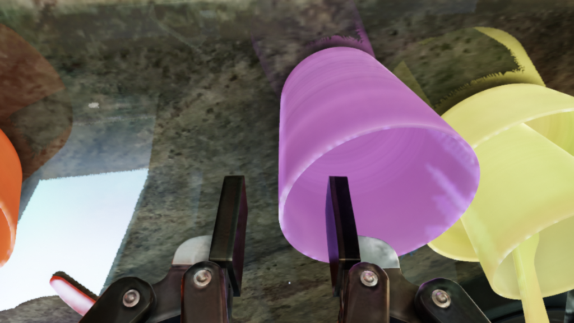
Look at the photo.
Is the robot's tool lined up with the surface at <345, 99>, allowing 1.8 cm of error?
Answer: Nope
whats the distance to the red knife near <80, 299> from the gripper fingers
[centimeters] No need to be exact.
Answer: About 24 cm.
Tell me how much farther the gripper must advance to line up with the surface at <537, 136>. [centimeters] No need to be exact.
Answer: Around 6 cm forward.
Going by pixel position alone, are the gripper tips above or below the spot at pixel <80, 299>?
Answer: In the photo, the gripper tips are above the spot at pixel <80, 299>.
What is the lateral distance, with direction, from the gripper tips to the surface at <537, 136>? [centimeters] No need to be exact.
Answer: Maybe 14 cm right.
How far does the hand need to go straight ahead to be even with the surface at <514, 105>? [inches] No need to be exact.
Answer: Looks like 2 in.
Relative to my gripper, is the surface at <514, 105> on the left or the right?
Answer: Looks like right.
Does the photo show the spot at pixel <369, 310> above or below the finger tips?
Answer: The spot at pixel <369, 310> appears below the finger tips in the photo.
